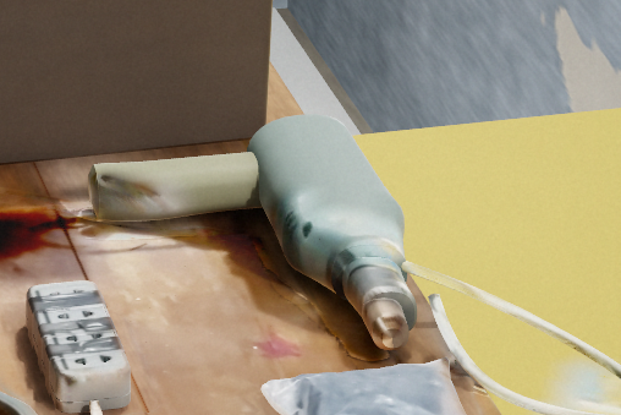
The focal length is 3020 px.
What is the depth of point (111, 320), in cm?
200.4
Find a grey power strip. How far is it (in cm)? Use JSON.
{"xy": [58, 318], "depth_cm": 200.6}
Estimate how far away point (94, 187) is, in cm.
216.8
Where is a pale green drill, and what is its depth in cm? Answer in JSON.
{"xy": [314, 229], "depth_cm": 207.6}
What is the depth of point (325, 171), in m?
2.12
